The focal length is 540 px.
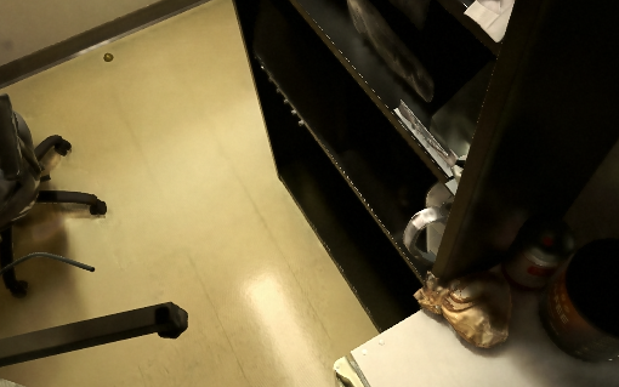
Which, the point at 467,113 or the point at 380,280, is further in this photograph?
the point at 380,280

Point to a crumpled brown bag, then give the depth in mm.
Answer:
[465,296], 951 mm

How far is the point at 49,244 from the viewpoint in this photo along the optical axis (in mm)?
2092

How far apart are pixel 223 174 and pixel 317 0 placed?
1.276 meters

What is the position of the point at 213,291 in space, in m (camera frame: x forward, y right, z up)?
(1.943, -0.347, -0.353)

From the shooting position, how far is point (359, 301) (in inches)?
73.32

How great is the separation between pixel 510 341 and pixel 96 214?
1672 millimetres

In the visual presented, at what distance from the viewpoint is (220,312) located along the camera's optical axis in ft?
6.244

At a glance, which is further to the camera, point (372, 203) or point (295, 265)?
point (295, 265)

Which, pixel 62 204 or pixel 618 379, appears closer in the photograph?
pixel 618 379

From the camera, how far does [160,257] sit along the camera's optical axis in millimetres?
2026

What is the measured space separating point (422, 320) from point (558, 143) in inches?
16.80

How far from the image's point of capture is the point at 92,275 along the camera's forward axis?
2.011 m

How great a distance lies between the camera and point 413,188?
1261 millimetres

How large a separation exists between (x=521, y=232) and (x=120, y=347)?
146.9cm

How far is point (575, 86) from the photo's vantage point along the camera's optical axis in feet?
1.963

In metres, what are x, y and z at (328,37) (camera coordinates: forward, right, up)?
(0.951, 0.034, 0.279)

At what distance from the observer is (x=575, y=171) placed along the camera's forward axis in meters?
0.879
